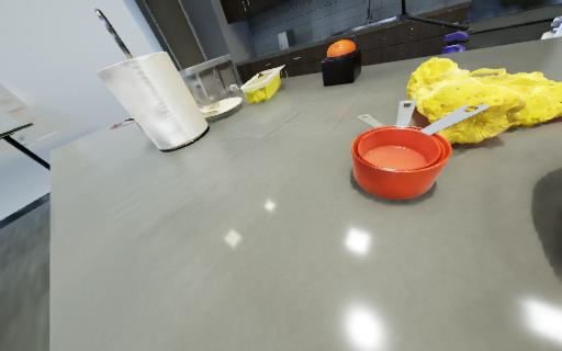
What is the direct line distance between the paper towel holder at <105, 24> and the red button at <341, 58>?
57.9 cm.
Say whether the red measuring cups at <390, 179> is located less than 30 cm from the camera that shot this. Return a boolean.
True
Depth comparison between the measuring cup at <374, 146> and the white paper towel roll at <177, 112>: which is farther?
The white paper towel roll.
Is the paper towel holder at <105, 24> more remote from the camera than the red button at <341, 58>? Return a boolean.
False
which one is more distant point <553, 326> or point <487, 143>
Point <487, 143>.
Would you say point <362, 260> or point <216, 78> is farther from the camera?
Point <216, 78>.
